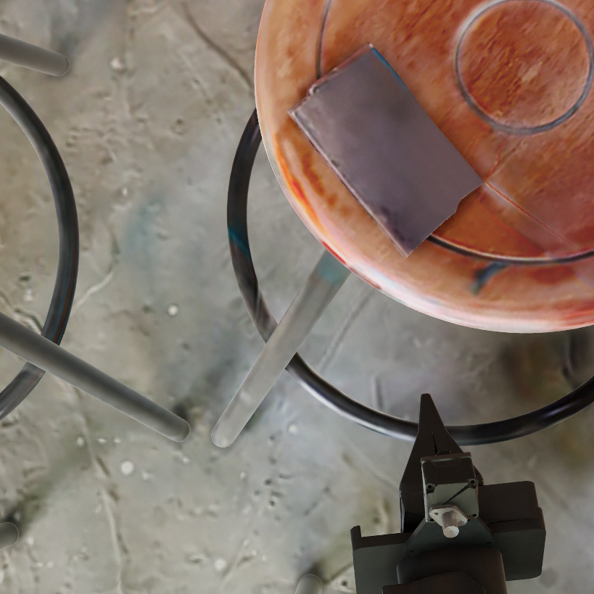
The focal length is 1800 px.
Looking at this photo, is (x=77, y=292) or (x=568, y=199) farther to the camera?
(x=77, y=292)

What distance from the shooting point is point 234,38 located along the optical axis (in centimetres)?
191.5

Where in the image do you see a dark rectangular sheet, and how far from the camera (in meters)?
[378, 153], 1.101 meters

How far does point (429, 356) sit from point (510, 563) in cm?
88.7

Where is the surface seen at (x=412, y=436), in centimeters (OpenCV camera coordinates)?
(10.0, 12.1, 156.2)

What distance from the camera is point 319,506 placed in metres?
1.833

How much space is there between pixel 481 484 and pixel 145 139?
3.331ft

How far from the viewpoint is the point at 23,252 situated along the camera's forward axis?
1883mm

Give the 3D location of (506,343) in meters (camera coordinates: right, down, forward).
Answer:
(0.216, 0.048, 1.855)

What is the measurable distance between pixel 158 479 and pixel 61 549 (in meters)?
0.121

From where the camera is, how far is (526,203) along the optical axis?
43.25 inches

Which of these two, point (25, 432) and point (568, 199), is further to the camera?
point (25, 432)

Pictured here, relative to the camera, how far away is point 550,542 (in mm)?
1822

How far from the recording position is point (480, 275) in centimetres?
109.0

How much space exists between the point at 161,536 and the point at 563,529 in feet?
1.341

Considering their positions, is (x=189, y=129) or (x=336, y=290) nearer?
(x=336, y=290)

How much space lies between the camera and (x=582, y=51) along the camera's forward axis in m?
1.113

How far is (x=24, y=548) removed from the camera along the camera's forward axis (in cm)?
183.4
